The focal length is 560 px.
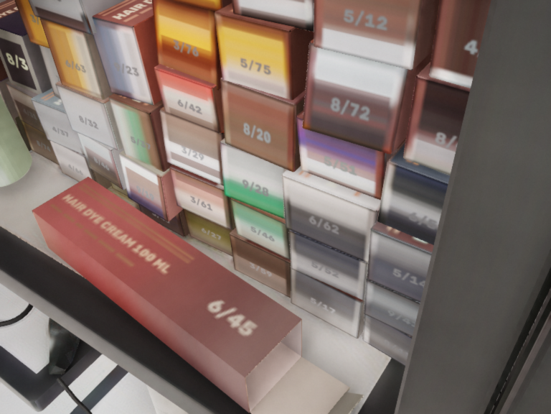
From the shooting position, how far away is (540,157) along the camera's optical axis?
0.103 metres

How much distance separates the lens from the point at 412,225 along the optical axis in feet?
0.778

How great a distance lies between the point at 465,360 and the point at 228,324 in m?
0.160

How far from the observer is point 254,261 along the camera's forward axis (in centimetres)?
34.2

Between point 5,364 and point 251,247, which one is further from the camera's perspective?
point 5,364

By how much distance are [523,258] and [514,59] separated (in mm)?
44

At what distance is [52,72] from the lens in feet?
1.237

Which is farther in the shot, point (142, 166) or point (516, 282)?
point (142, 166)

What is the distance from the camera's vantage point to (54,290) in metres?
0.357

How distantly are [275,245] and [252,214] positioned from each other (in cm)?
2.3

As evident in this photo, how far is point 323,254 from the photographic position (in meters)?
0.294

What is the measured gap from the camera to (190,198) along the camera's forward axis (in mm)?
342

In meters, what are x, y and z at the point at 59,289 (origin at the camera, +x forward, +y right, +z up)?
(0.357, -0.138, -0.052)

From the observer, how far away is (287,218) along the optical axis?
291mm

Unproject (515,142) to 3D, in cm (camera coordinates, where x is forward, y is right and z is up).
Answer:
(10.4, 4.5, 1.2)

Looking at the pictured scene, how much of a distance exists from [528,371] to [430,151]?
99mm

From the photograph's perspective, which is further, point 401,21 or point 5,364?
point 5,364
